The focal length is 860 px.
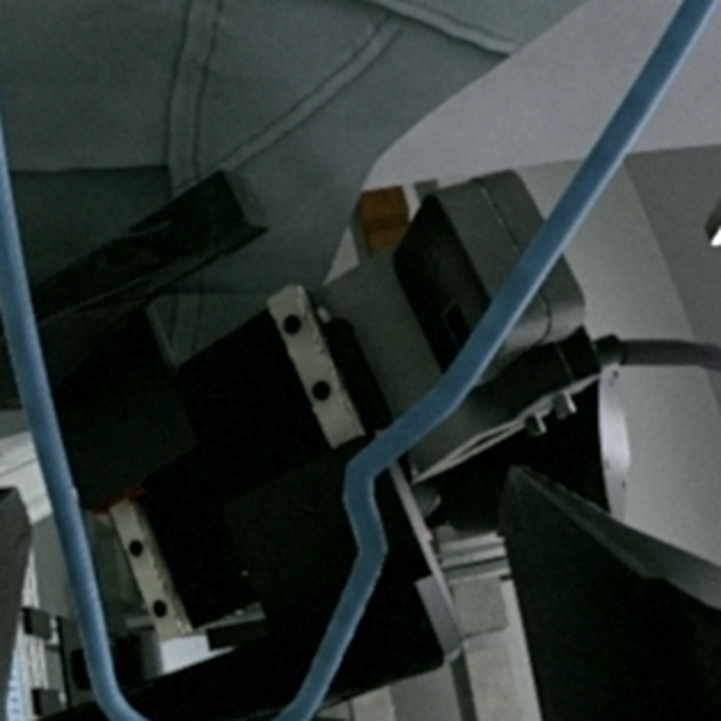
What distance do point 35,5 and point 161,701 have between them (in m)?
0.179

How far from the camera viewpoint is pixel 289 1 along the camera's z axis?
0.218 meters

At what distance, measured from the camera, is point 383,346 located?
0.231 m

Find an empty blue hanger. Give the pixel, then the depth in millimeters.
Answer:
(65,497), 122 millimeters

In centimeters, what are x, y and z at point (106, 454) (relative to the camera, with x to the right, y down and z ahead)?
(-7.6, 2.8, 24.9)

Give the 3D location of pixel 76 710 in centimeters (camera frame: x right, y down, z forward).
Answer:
(-6.4, 7.9, 17.4)

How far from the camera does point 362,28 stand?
0.229 m

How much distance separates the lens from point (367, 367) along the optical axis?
0.751 ft

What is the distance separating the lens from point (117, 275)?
216mm

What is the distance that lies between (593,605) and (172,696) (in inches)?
4.45

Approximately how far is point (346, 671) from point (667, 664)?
11.5 cm

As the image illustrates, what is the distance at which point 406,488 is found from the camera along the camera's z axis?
0.216 m

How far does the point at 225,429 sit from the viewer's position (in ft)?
0.810

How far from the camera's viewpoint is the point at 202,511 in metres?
0.249
